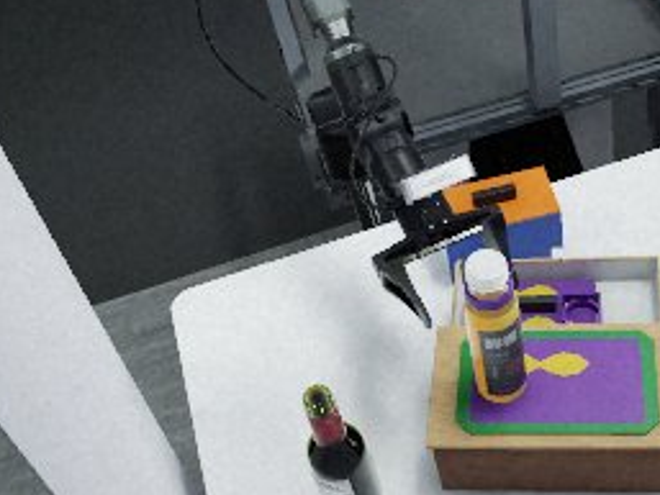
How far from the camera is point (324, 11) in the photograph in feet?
3.596

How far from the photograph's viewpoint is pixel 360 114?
3.577 feet

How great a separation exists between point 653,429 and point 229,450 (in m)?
0.488

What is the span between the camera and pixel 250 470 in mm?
1170

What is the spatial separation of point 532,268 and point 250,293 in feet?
1.272

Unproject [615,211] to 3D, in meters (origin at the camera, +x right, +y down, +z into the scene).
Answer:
(0.379, -0.048, 1.329)

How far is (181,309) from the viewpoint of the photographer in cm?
136.8

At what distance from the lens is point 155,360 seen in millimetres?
2316

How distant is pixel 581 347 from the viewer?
1.063 metres

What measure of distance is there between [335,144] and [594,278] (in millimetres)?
401

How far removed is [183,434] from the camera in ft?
7.077

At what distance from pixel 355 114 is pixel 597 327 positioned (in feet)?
1.141

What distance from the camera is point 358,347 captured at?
4.137 ft

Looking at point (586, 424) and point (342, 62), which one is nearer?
point (586, 424)

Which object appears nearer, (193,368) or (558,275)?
(558,275)

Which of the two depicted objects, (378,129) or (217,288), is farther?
(217,288)

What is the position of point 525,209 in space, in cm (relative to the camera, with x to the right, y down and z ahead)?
(24.0, -4.8, 124.0)
